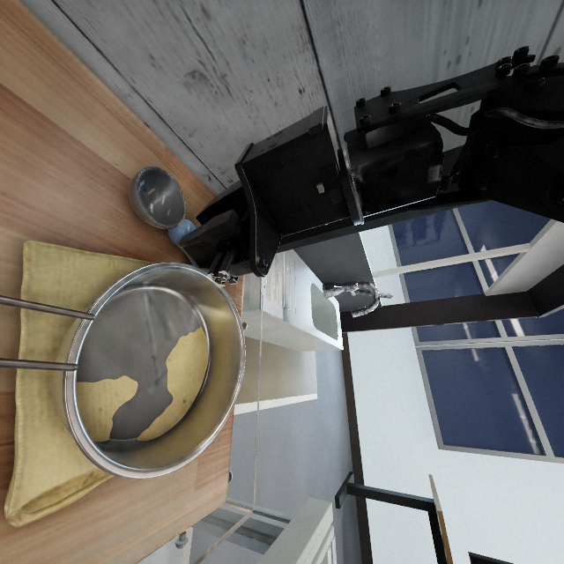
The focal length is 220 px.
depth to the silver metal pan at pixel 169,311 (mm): 141
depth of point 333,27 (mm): 112
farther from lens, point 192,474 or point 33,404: point 192,474
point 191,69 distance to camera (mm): 128
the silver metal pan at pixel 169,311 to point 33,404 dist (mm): 67
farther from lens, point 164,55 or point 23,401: point 164,55
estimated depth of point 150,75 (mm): 130
